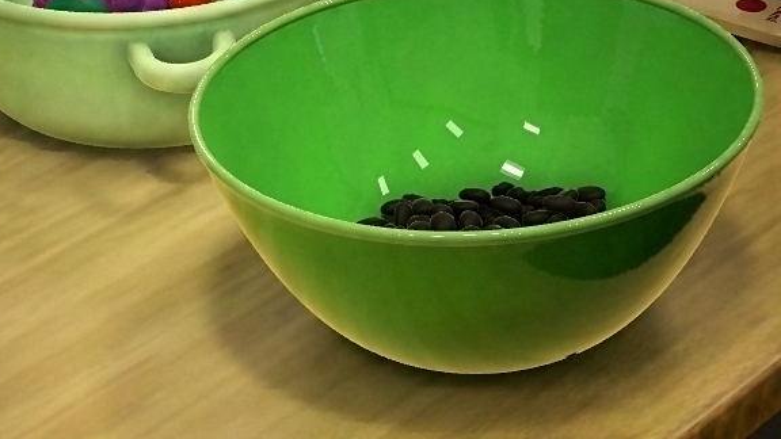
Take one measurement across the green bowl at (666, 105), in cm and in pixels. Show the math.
Real span ≈ 13.8 cm
Edges: (208, 173), (737, 173)
Apparent span = 737 - 208 = 529 px
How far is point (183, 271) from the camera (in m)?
0.74
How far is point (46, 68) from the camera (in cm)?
79.2
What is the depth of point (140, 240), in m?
0.76
